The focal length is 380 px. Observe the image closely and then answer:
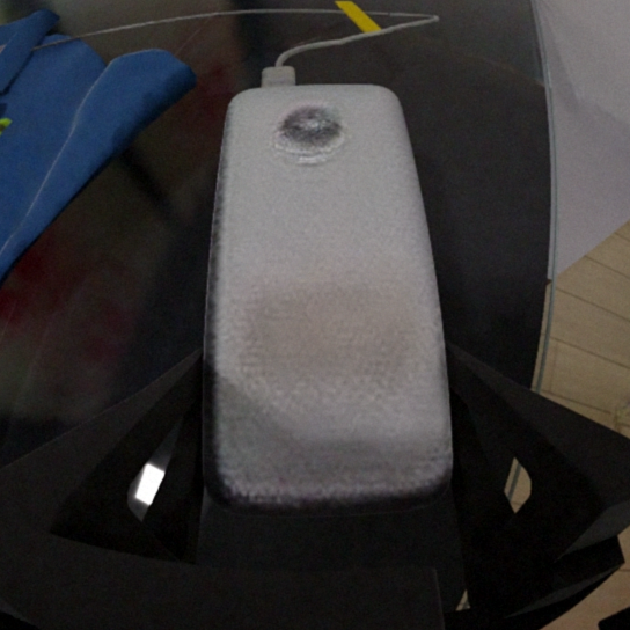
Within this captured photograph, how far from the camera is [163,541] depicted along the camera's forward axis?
0.083 meters

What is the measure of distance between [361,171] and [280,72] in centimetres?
7.2

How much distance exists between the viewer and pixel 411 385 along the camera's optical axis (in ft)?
0.328

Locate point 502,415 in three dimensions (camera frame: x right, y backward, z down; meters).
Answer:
(0.040, -0.071, 0.021)

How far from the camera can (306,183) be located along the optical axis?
0.118m

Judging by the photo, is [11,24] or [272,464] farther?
[11,24]

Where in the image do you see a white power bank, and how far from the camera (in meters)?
[338,405], 0.099 meters

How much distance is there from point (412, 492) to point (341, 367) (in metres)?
0.040

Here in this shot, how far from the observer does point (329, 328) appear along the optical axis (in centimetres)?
10.5

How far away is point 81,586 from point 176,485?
6.1 cm

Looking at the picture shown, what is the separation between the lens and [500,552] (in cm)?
6.6

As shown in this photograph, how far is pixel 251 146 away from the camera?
12.3cm

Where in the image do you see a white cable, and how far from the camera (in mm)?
(363, 21), 193 mm

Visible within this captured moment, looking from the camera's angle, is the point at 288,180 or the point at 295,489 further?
the point at 288,180

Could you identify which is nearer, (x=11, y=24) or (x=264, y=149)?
(x=264, y=149)

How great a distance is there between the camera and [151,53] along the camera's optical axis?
0.565ft

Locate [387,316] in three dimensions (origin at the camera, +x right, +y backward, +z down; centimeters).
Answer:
(2.0, -10.5, 0.1)

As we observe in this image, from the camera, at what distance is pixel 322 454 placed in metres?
0.095

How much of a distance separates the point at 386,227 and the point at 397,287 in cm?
2.0
